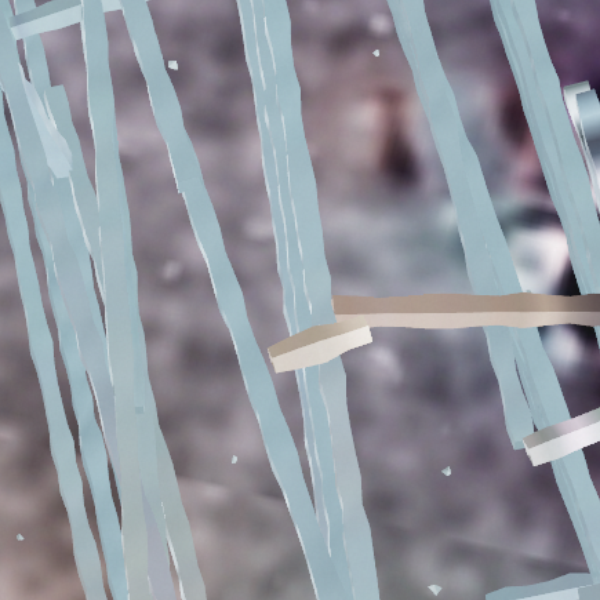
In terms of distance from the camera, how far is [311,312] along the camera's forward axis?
58.5cm

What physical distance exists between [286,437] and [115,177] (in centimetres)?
8.3

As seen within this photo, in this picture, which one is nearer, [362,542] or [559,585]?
[362,542]

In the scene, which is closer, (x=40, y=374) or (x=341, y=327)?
(x=341, y=327)

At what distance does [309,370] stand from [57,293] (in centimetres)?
13.0

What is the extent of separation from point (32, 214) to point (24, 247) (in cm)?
2.2

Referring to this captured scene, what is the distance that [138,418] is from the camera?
2.221 ft

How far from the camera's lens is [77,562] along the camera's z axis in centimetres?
68.6

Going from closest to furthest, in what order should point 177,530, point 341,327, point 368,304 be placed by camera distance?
1. point 341,327
2. point 368,304
3. point 177,530

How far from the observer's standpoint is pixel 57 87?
714mm

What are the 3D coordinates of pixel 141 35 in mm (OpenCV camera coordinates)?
(-27, -46, 588)

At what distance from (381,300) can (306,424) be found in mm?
35

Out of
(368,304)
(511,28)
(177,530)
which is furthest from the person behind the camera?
(511,28)

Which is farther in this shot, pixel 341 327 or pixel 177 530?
pixel 177 530

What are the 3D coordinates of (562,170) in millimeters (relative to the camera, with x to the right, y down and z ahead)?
(53, -26, 690)

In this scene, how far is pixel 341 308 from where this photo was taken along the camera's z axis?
0.60 m

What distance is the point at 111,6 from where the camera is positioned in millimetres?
691

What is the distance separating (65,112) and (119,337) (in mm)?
95

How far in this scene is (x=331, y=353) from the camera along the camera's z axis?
0.56 m

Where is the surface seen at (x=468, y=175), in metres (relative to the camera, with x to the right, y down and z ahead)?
(0.032, -0.024, 0.654)

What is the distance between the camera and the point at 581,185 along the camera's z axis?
0.69 meters

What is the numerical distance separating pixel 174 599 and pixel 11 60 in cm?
11.6

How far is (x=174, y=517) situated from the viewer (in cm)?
67.2
